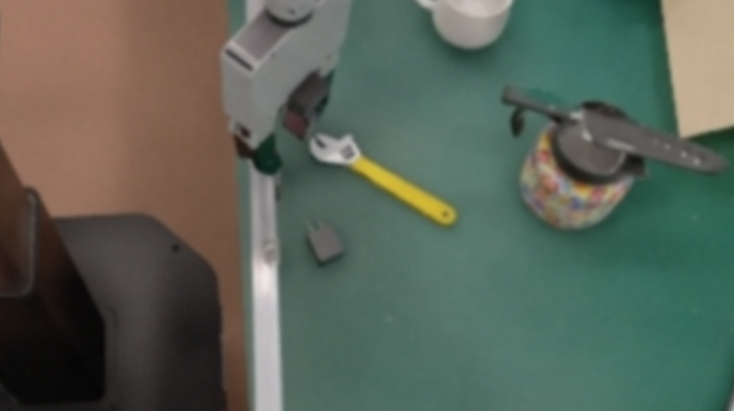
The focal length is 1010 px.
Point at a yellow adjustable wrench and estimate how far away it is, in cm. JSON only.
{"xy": [405, 190], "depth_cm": 122.4}
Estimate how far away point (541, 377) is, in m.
1.144
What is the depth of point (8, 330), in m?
1.244
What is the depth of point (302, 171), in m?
1.246
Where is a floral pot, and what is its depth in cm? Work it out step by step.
Position in the image: (564, 180)
Edges: (528, 152), (616, 203)
Size in the image = √((616 − 528)² + (203 − 152)²) = 102 px
True size ≈ 11.3 cm
Depth = focal length × true size / size in the image = 1010 × 11.3 / 102 = 111.9 cm
